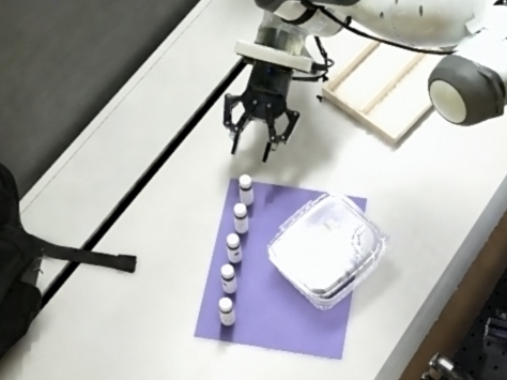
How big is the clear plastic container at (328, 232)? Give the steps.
Actual span ≈ 18.6 cm
Opposite edges: (292, 283), (364, 212)
Span in the image = sqrt((364 - 292)^2 + (283 - 212)^2) = 101 px
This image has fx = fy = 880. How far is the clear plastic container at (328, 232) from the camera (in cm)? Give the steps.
Distance from the camera = focal length * actual span / span in the image = 880 * 18.6 / 101 = 162.1 cm
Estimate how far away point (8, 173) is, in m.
1.497
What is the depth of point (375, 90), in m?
1.753
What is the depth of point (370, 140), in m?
1.709
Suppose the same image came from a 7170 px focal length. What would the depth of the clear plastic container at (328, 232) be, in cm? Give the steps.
Distance from the camera = focal length * actual span / span in the image = 7170 * 18.6 / 101 = 1320.4 cm
